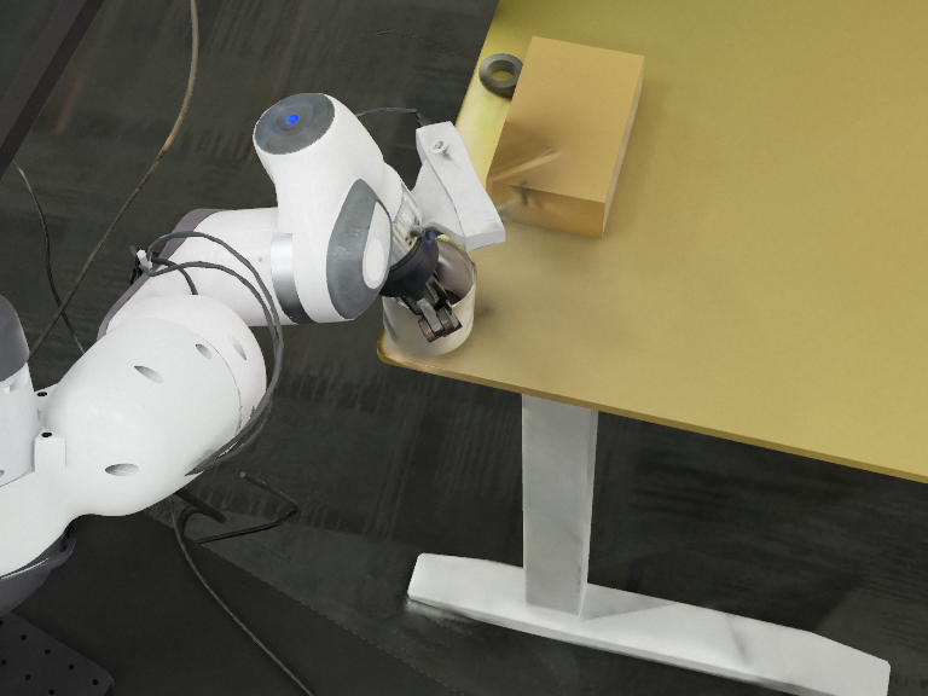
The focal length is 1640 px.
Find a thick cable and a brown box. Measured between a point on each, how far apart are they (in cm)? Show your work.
Thick cable: pixel (195, 35), depth ≈ 137.5 cm
Brown box: pixel (564, 99), depth ≈ 174.0 cm
Offset across the image ≈ 33.3 cm
Depth offset = 174.0 − 137.5 = 36.5 cm
Distance = √(offset across the image² + depth offset²) = √(33.3² + 36.5²) = 49.4 cm
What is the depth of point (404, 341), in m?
1.609
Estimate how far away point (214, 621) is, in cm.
138.4
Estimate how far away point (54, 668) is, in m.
1.350
